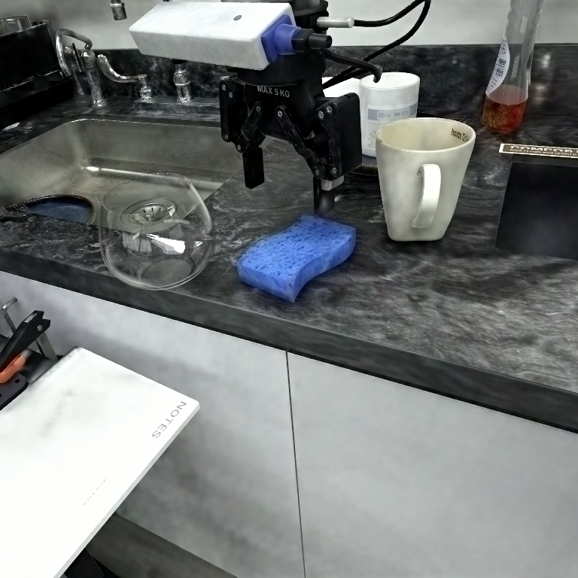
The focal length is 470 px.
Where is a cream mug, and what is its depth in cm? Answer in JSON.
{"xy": [426, 179], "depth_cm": 42.4}
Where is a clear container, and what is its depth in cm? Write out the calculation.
Pixel: (165, 245)
Edge pixels: (98, 231), (215, 231)
Apparent span = 215 - 98 = 117 px
Real span ~ 11.4 cm
Distance = focal length * real span / apparent span = 470 * 11.4 / 117 = 45.8 cm
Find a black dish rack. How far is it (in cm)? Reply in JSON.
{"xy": [4, 68], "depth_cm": 100.2}
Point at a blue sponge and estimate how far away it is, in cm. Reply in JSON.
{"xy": [304, 255], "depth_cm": 47.7}
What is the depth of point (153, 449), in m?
0.480
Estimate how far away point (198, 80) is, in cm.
102.0
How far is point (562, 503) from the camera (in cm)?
42.2
